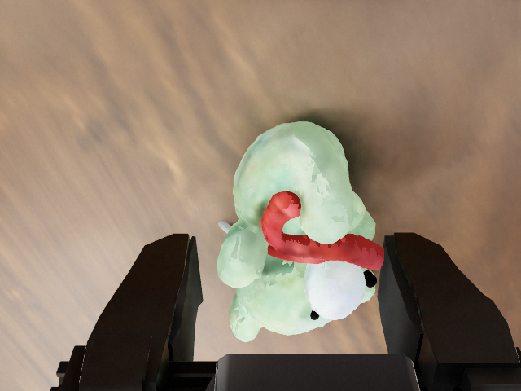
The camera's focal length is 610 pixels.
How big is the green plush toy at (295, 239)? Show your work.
Real span ≈ 5.5 cm
Edges: (270, 128), (316, 328)
Apparent span = sqrt((316 - 270)^2 + (328 - 128)^2) = 205 px
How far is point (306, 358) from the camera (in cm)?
8.8
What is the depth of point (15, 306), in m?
0.200
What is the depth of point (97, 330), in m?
0.124
